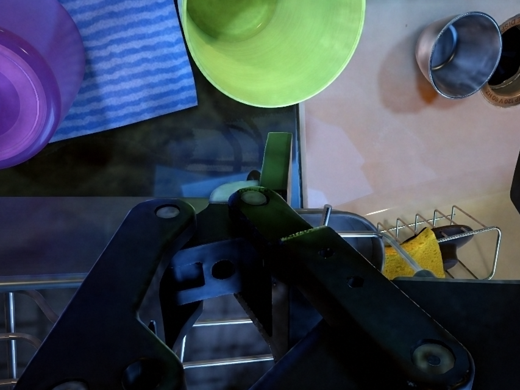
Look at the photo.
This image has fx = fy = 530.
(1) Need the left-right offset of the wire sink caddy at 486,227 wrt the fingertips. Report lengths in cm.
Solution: 15.7 centimetres to the right.
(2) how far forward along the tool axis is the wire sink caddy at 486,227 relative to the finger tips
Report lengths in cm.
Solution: 30.0 centimetres.
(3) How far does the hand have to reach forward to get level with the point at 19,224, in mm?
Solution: 28 millimetres.
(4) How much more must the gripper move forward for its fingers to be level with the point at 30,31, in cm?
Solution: 5.1 centimetres.
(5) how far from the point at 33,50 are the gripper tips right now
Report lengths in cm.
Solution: 13.7 centimetres.
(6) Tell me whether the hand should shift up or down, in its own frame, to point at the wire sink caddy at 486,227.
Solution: Down.
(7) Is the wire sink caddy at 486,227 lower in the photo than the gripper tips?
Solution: Yes.
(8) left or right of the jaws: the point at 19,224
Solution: Left.
